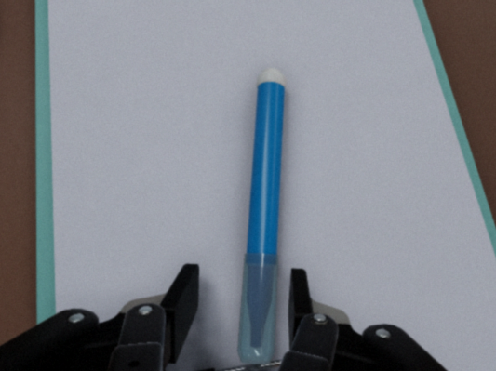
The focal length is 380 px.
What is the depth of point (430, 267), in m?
0.181
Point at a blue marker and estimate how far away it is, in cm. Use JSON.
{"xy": [261, 231], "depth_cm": 16.8}
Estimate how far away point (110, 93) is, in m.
0.201
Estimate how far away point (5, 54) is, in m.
0.214
